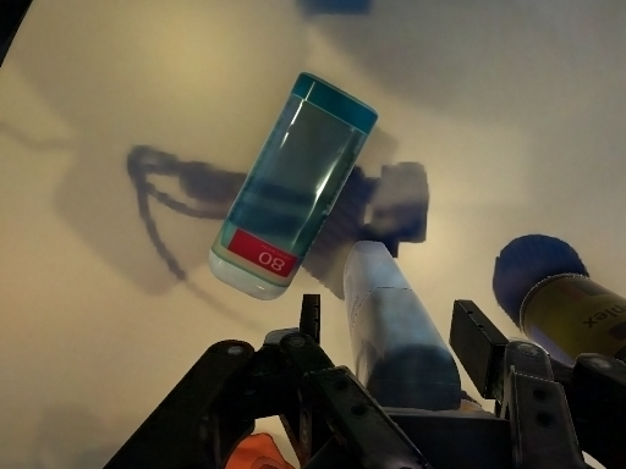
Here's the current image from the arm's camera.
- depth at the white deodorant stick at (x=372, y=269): 0.177 metres
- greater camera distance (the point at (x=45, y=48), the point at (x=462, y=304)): The point at (x=45, y=48)
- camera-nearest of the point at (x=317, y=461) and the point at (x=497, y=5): The point at (x=317, y=461)
